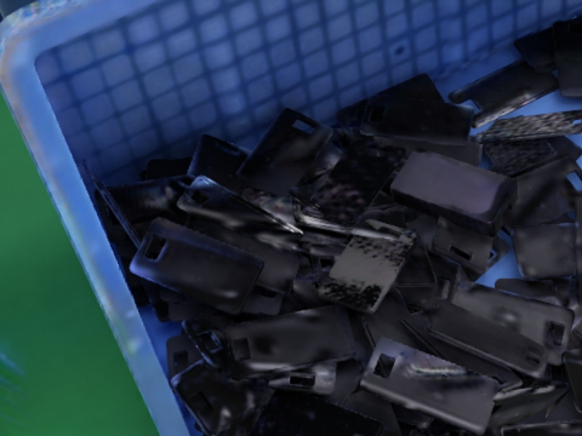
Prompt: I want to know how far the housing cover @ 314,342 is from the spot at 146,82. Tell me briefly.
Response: Roughly 7.2 inches in a straight line.

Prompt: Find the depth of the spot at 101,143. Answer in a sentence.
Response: The depth is 29.9 inches.

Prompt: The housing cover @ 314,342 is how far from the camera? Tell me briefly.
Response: Approximately 26.9 inches.

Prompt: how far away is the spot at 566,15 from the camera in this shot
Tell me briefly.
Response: Somewhere near 34.2 inches.

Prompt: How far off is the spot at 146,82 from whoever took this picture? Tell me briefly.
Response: Roughly 29.2 inches.

